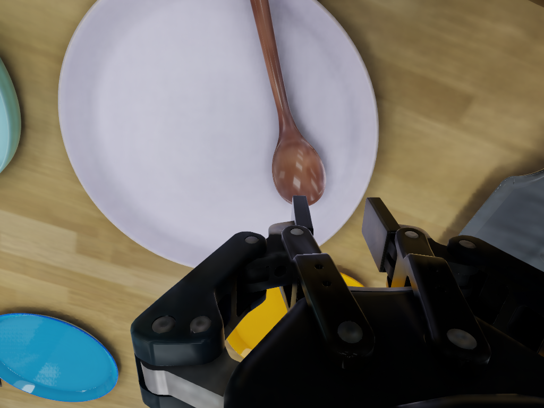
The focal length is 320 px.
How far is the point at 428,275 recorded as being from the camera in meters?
0.10

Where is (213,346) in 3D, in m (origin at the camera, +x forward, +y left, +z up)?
(0.081, 0.015, -0.036)

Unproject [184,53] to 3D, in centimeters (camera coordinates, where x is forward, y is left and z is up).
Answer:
(23.7, 6.4, 11.0)

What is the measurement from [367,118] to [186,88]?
0.458 feet

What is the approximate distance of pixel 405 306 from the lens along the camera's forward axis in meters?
0.09

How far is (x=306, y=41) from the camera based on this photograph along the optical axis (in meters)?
0.23

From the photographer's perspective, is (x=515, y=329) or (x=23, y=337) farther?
(x=23, y=337)

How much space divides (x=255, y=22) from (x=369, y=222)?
0.473 feet

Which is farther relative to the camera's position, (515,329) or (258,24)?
(258,24)

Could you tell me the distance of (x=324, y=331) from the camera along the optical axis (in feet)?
0.25

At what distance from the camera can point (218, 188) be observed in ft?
0.95

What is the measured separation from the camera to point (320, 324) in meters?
0.08

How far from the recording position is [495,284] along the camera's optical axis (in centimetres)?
11.5

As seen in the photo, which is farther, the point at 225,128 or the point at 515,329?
the point at 225,128

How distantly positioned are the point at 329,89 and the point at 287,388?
0.22 metres

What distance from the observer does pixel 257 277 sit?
0.12 meters

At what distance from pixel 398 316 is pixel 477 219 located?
0.23m
